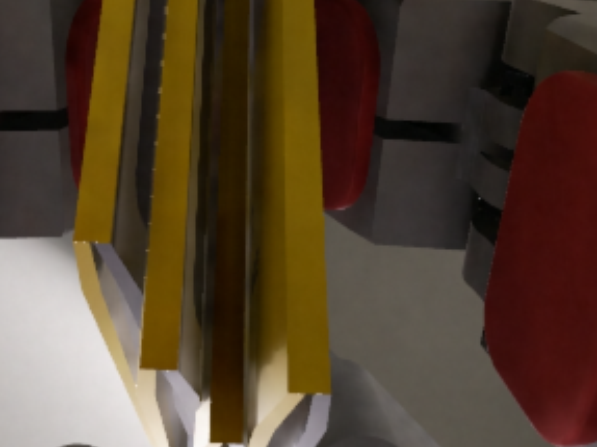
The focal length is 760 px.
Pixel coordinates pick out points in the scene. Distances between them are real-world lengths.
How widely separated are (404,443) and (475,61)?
73mm

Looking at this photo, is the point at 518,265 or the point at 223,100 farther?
the point at 518,265

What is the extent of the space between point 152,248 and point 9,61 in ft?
0.220

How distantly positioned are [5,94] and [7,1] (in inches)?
0.46

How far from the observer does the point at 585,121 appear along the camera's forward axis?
63 mm

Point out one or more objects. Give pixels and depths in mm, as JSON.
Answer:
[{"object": "flat carton", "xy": [159, 333], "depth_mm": 35}]

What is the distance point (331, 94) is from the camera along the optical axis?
108 millimetres

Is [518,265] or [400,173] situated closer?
[518,265]

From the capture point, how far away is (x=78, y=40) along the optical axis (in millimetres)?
95

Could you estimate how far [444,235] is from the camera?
10.9 centimetres

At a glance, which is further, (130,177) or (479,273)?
(479,273)

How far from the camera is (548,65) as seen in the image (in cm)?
7.4

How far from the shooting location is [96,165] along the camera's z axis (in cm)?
3.6

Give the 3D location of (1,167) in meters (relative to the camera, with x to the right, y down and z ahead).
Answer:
(-0.040, -0.008, 0.098)

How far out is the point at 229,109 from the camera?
4.8 centimetres

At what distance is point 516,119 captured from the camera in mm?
92

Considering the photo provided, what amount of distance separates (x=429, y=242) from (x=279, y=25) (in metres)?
0.071

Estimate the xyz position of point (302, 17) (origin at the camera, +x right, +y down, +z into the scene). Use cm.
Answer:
(0.0, -1.1, 4.2)
